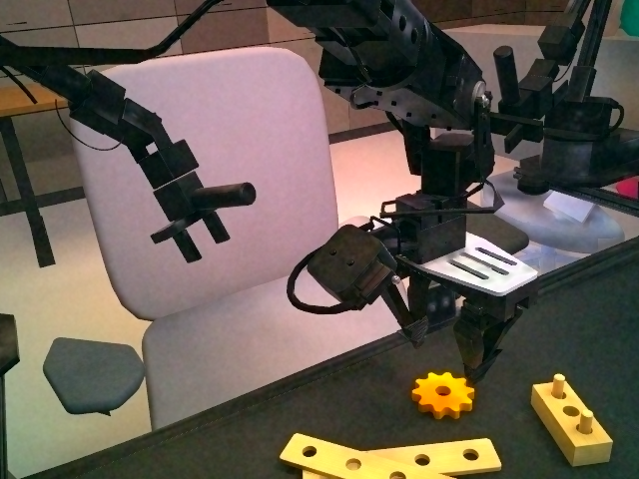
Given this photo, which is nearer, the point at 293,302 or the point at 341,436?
the point at 293,302

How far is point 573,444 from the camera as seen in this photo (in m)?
0.417

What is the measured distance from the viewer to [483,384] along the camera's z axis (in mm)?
515

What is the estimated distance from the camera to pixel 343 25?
25.0 centimetres

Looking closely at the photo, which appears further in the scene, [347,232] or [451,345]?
[451,345]

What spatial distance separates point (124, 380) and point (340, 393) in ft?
1.461

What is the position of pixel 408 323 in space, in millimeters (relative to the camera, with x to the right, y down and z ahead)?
(80, 75, 501)

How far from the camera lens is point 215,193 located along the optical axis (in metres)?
0.587

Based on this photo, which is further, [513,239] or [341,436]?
[513,239]

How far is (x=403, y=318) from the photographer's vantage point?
49.5cm

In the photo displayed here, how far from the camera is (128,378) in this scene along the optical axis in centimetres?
83.5

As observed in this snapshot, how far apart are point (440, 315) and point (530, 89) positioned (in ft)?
1.197

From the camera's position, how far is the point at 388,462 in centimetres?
42.7

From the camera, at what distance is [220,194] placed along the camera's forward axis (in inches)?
22.90

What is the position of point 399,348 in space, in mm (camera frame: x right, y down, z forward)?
(82, 111, 571)

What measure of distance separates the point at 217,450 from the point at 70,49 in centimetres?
38.8

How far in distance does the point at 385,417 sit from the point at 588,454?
0.518ft
